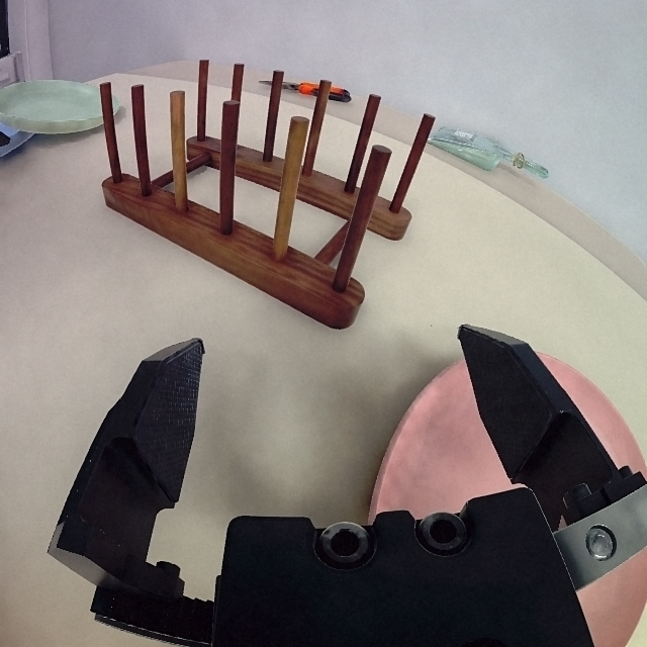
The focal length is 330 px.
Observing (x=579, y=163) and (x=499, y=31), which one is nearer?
(x=499, y=31)

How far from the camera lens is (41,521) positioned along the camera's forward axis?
0.287ft

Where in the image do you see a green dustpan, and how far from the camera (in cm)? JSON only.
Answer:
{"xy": [484, 157], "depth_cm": 40.4}

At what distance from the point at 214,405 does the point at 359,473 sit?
2.77 inches

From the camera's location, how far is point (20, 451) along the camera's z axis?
0.101 m

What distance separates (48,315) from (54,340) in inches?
0.79

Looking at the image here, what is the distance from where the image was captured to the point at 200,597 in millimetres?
90

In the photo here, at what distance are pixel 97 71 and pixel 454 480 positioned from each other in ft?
5.170

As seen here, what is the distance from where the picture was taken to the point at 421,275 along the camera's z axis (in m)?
0.225

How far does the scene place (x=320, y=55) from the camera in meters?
0.529

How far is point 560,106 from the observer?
15.12 inches

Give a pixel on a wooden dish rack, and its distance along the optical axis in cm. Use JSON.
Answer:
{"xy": [308, 293], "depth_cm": 17.0}

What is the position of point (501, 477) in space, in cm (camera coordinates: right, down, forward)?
(8.8, 7.6, 13.7)

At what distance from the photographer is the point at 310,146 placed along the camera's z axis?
225 mm

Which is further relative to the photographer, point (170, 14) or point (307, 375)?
point (170, 14)

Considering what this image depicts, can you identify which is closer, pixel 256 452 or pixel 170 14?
pixel 256 452

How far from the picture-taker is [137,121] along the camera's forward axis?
6.03 inches

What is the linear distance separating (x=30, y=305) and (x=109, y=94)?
0.469 ft

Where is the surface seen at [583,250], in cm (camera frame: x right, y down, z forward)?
(34.5, -9.7, 34.3)
